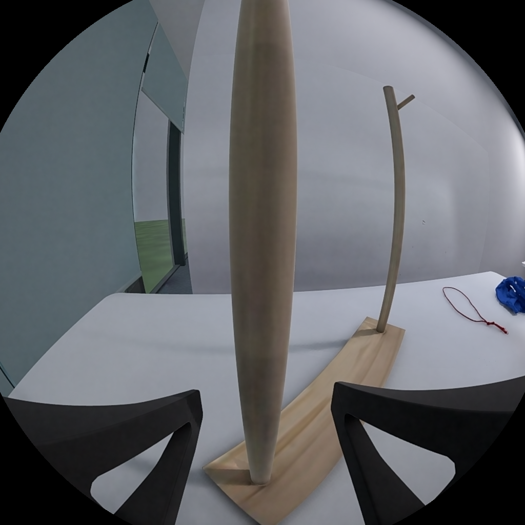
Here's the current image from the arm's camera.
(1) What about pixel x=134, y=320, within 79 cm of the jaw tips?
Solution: yes
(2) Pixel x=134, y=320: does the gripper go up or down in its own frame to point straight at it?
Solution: It's down.
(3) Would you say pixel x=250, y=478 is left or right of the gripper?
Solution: Should be left.
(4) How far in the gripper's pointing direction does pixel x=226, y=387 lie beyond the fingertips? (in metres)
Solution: Approx. 0.150 m.
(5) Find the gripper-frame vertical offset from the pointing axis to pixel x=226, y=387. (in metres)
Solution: Move the gripper 0.089 m down.
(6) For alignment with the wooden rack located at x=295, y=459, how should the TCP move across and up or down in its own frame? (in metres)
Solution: Move 0.026 m right and 0.108 m down.
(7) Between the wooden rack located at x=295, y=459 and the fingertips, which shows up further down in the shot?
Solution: In the shot, the wooden rack located at x=295, y=459 appears further down.
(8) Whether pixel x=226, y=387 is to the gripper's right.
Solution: no
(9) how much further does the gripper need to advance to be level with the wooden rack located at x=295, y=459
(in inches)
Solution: Something like 2.0 in.
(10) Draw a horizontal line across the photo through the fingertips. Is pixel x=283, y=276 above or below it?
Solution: In the photo, pixel x=283, y=276 is above the fingertips.
